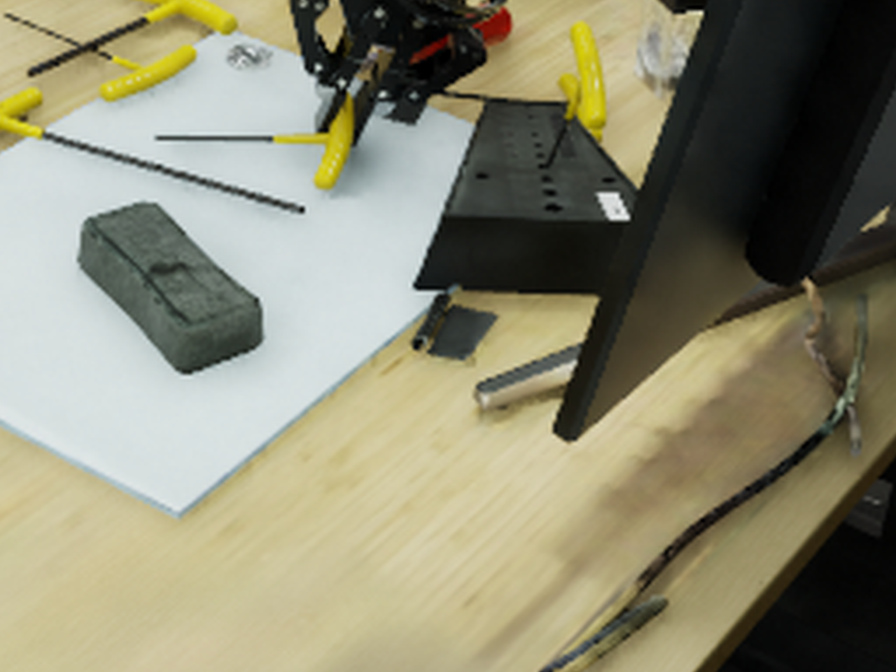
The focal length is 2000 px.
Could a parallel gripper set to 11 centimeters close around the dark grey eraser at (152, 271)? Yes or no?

yes

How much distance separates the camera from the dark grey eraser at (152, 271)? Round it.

About 110 centimeters from the camera.

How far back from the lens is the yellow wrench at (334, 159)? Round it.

Approximately 123 centimeters.

